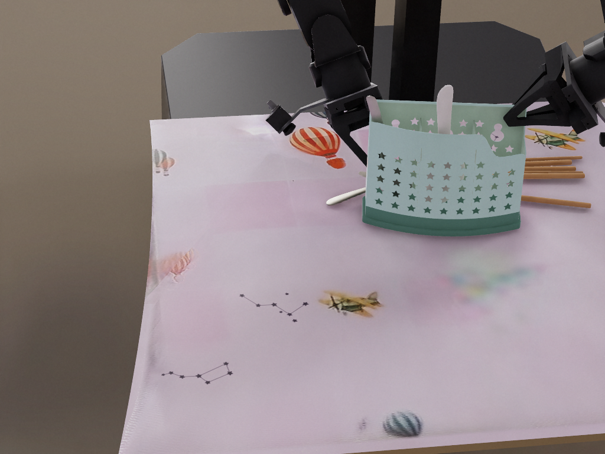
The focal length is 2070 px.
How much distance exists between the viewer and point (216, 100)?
3.12m

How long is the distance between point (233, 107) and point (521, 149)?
0.75m

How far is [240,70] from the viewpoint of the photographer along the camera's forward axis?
3.20 m

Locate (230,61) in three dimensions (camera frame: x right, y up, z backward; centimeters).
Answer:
(-11.2, 25.7, -321.7)

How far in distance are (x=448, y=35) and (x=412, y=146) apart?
3.068ft

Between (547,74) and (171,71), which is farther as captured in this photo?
(171,71)

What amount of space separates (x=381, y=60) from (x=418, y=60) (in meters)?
0.28

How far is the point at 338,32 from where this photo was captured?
246.7 cm

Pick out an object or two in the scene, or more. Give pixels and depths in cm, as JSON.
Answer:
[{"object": "single wooden chopstick", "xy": [550, 200], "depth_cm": 252.3}, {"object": "white utensil", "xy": [447, 100], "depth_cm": 235.6}]

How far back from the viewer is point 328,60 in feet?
8.12

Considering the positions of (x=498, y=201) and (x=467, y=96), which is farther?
(x=467, y=96)

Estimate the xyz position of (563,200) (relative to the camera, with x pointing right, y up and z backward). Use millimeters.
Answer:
(319, 33, -2524)

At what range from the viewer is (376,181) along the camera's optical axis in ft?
8.02

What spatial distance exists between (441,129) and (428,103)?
0.06m

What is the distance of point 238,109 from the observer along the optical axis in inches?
122.32

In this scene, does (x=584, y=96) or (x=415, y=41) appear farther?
(x=415, y=41)

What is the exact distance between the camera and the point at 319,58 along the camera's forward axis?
2.47 m

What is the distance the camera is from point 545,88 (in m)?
2.39
